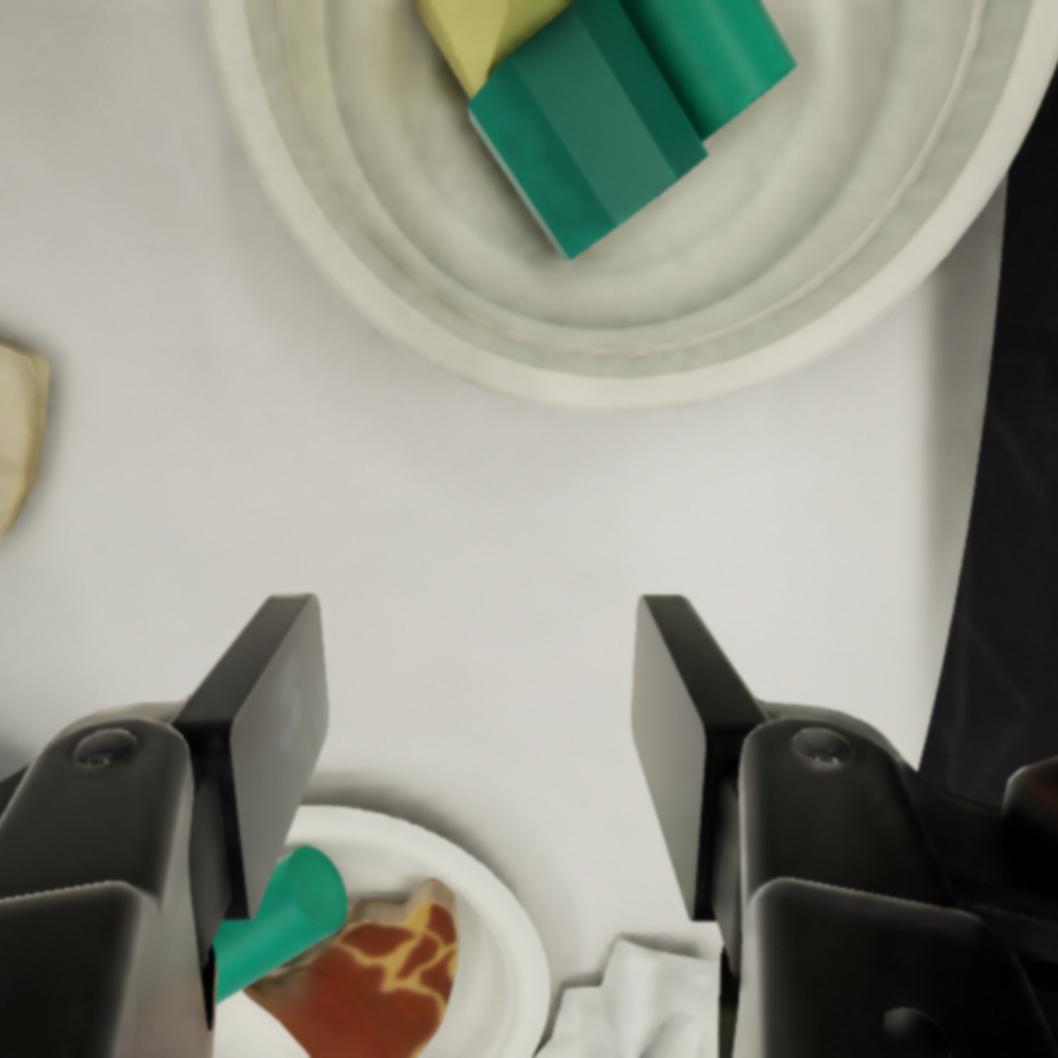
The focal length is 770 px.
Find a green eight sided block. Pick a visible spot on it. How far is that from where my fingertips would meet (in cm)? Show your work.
Where the fingertips would meet: at (477, 649), depth ≈ 10.9 cm
Green eight sided block: at (581, 184), depth ≈ 16.2 cm
Ahead = object depth − fingertip depth = 16.2 − 10.9 = 5.3 cm
Right of the fingertips ≈ 2.1 cm
Down from the fingertips ≈ -9.0 cm
Straight-line distance = √(ahead² + right² + down²) = √(5.3² + 2.1² + (-9.0)²) = 10.7 cm
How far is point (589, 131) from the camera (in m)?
0.158
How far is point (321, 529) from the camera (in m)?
0.229
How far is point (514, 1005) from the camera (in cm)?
26.4
